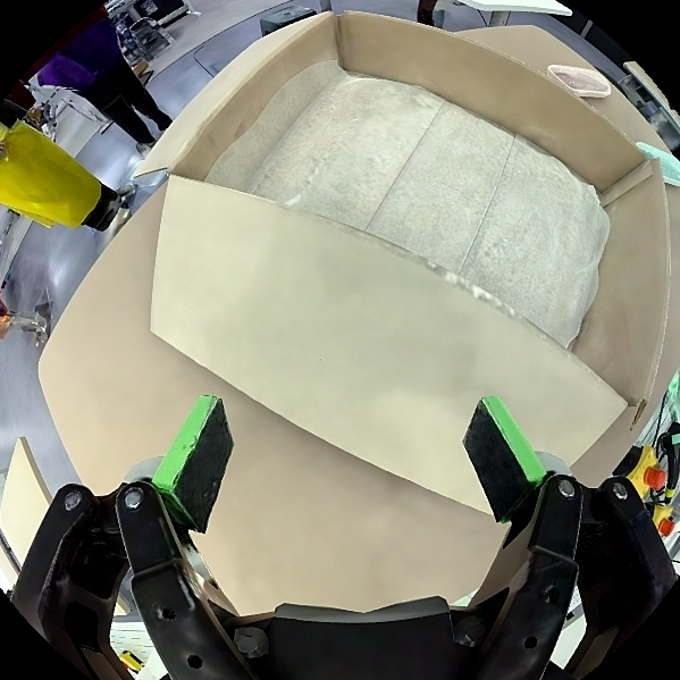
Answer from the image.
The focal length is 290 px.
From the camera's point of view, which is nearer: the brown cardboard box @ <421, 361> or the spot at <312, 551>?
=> The brown cardboard box @ <421, 361>.
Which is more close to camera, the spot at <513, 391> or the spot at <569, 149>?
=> The spot at <513, 391>.
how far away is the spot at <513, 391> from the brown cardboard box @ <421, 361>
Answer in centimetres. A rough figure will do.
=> 6 cm.
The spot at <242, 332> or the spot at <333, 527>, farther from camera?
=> The spot at <333, 527>.
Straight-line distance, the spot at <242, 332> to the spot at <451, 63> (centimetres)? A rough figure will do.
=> 33 cm.
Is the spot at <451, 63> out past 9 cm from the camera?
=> Yes.
